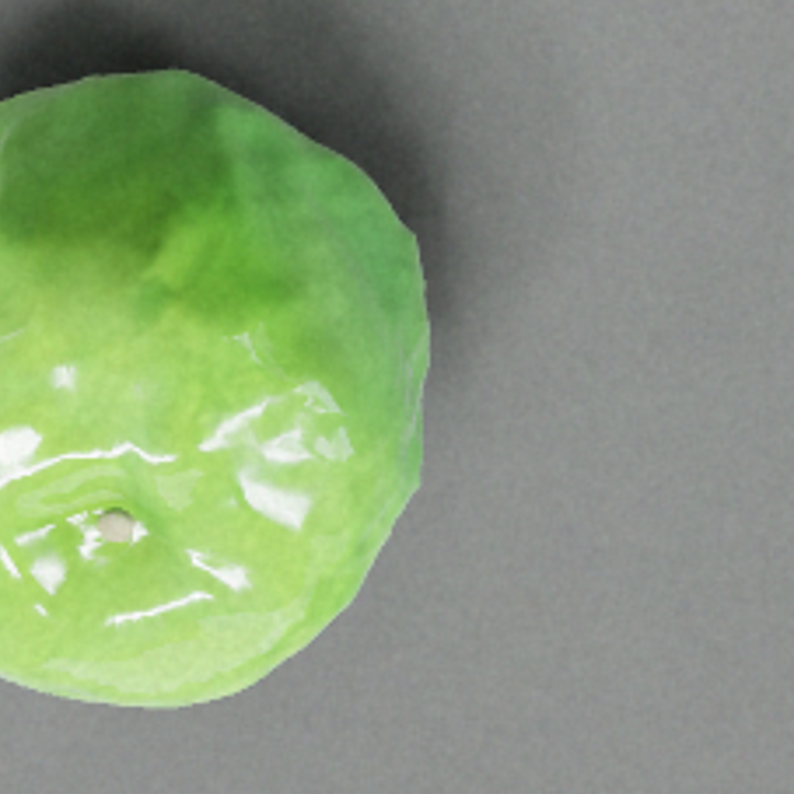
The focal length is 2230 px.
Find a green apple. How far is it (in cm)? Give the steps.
Position in the image: (33, 410)
Endpoints: (111, 702), (156, 70)
Apparent size = sqrt((156 - 111)**2 + (702 - 70)**2) = 634 px
Real size ~ 7.8 cm
Depth = focal length * real size / apparent size = 2230 * 7.8 / 634 = 27.4 cm
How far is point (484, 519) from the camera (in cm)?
34.2
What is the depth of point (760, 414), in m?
0.33
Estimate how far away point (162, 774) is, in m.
0.37
